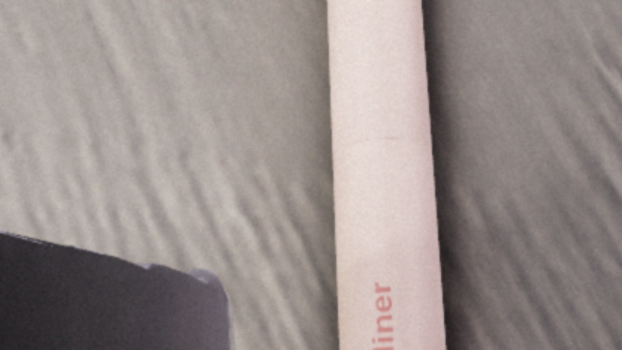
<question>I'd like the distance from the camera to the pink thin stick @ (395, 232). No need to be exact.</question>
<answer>11 centimetres</answer>
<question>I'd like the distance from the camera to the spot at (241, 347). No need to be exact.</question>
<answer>12 centimetres</answer>
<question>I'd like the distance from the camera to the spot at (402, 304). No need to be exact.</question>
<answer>11 centimetres</answer>
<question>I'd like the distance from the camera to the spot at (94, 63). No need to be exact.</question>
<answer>13 centimetres</answer>
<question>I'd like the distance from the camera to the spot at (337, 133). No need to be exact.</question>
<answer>12 centimetres</answer>
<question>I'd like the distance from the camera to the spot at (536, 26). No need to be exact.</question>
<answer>14 centimetres</answer>
